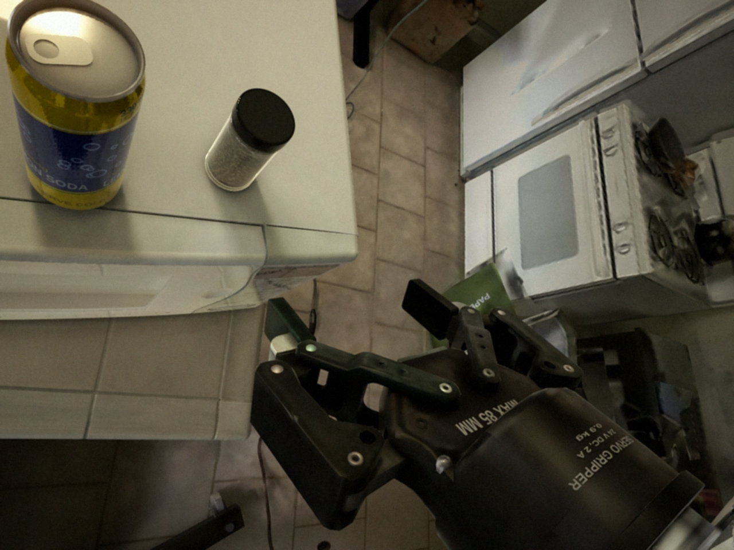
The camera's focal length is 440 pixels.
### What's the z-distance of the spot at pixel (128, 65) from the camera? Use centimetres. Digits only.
20.8

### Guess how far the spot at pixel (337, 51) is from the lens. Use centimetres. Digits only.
48.3

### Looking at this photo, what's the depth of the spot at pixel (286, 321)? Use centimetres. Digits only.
19.7

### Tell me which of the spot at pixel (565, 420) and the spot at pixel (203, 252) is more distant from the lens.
spot at pixel (203, 252)

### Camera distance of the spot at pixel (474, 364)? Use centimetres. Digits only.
19.0

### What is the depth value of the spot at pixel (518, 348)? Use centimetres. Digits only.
23.0

